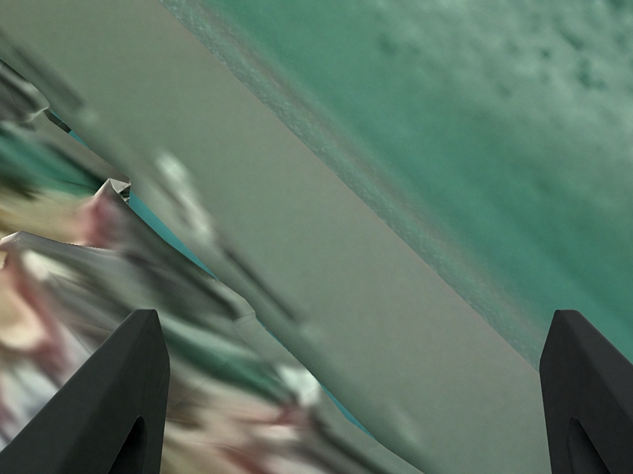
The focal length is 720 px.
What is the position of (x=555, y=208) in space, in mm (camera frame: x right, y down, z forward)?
(76, -9, 225)

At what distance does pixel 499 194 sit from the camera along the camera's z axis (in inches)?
8.88

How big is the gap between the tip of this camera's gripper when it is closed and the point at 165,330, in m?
0.080

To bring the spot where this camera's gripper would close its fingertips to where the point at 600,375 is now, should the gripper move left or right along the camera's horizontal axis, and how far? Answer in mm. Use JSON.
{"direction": "right", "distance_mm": 28}

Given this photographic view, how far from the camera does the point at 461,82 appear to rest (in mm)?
231

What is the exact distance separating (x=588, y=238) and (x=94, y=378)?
178 mm

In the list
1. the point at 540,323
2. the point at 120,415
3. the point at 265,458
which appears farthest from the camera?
the point at 540,323

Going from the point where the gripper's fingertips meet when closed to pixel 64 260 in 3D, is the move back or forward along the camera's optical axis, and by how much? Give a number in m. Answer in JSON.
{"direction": "forward", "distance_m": 0.062}

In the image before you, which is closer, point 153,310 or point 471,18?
point 153,310

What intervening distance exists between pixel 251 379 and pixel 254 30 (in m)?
0.116

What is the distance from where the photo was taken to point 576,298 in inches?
8.68

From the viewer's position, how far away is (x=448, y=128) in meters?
0.229

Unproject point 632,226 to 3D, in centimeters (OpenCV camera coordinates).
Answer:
(10.0, -0.3, 22.3)

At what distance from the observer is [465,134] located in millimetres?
229

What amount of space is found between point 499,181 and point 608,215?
0.036m

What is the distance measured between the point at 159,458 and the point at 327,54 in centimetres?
16.0

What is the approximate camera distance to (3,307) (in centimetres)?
16.5

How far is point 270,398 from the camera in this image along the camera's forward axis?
7.24 inches

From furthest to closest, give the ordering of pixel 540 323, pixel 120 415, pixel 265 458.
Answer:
pixel 540 323, pixel 265 458, pixel 120 415

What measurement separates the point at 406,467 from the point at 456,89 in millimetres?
119

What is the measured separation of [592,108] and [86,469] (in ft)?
0.658

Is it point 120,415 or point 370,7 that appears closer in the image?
point 120,415

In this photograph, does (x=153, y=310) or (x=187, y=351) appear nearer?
(x=153, y=310)

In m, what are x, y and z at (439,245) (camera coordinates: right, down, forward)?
(0.039, 0.003, 0.224)

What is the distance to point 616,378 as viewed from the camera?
8.4 cm

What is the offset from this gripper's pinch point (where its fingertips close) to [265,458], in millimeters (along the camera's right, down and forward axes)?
(-18, 37, 61)

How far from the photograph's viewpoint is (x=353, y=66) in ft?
0.763
